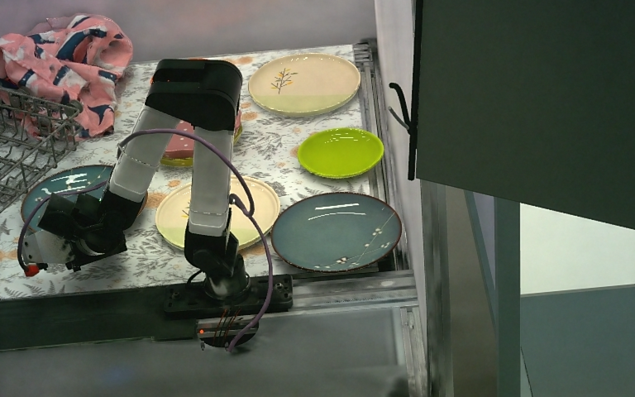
distance camera to the pale cream plate located at (x=320, y=82) ... 2.8 metres
spatial distance the bright green plate located at (x=321, y=149) to the pale cream plate located at (x=320, y=82) ... 0.2 metres
true distance the spot at pixel (x=104, y=351) to the grey metal dish rack located at (x=70, y=110) ... 0.6 metres
the grey blue plate located at (x=313, y=227) distance from lens ... 2.5 metres
the bright green plate located at (x=321, y=149) camera range ... 2.7 metres
estimated depth of the grey metal dish rack located at (x=70, y=110) ... 2.7 metres
